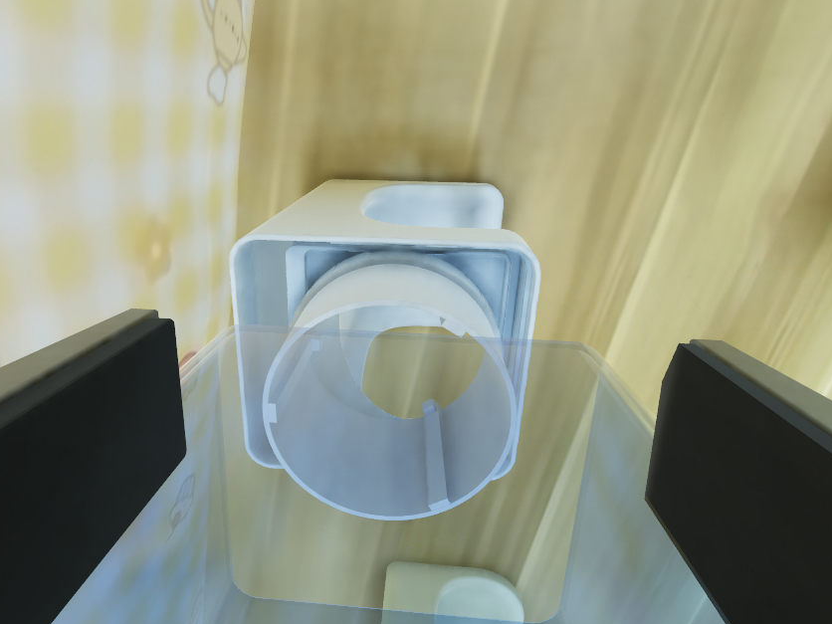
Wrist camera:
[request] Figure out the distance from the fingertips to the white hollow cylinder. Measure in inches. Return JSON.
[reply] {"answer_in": 3.9}
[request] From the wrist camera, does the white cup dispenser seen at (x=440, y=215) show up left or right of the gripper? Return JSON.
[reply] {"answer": "right"}
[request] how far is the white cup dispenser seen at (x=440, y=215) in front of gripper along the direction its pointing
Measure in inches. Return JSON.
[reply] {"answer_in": 11.8}
